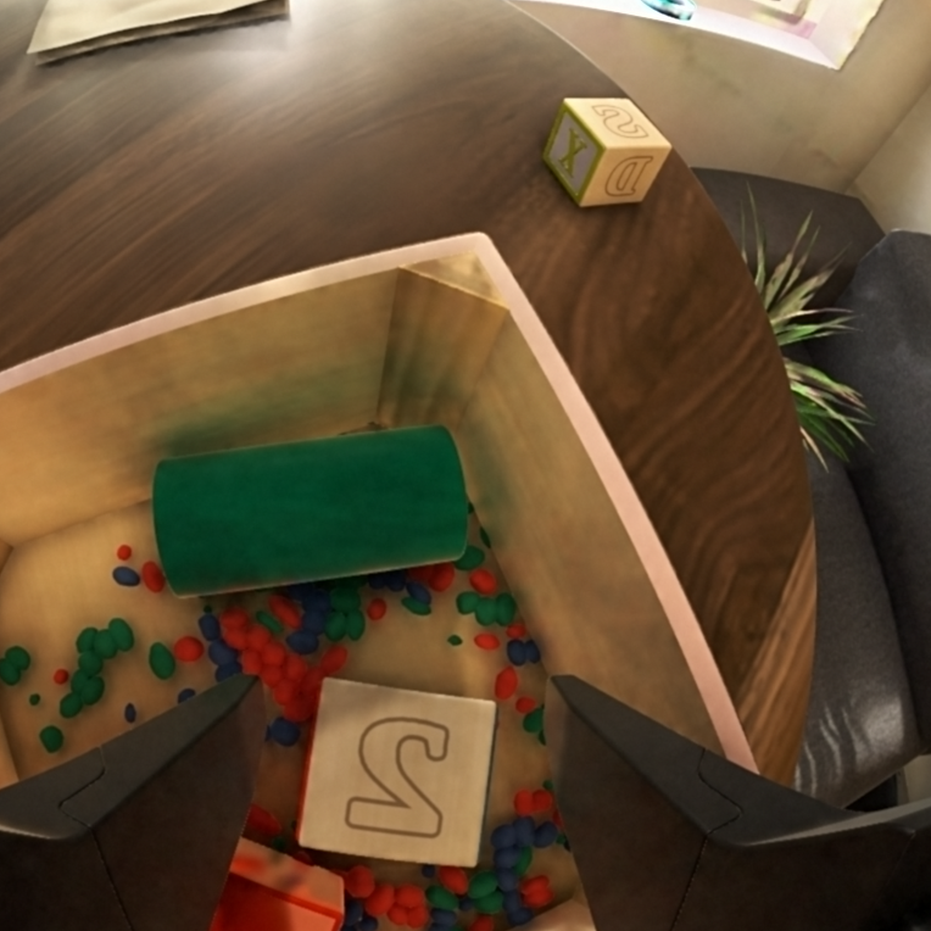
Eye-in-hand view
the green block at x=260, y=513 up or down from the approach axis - up
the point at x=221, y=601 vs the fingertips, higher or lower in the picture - higher
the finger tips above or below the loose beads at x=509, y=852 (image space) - above
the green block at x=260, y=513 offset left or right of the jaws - 2.6 cm left
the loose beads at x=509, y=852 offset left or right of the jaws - 2.2 cm right
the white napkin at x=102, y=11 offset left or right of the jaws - 15.4 cm left
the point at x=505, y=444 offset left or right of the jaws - 1.9 cm right
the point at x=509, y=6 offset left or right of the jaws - 5.3 cm right
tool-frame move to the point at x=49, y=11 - 18.5 cm left, 25.3 cm up, 17.1 cm forward
